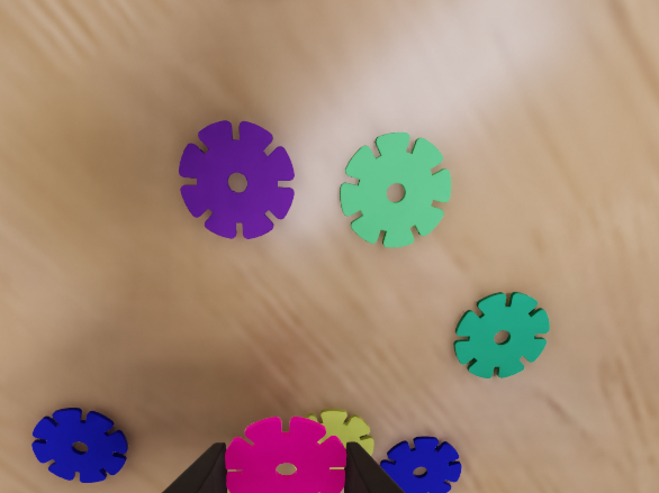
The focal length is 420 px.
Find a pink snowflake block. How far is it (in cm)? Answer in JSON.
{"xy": [309, 476], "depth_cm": 11.1}
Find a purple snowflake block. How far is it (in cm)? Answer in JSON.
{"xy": [263, 177], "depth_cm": 12.0}
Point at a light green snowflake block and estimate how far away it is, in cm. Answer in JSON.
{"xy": [414, 162], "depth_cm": 12.1}
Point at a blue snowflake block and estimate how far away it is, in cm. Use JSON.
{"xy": [96, 430], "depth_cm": 15.0}
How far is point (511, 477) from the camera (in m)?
0.173
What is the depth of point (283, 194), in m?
0.122
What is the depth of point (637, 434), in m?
0.168
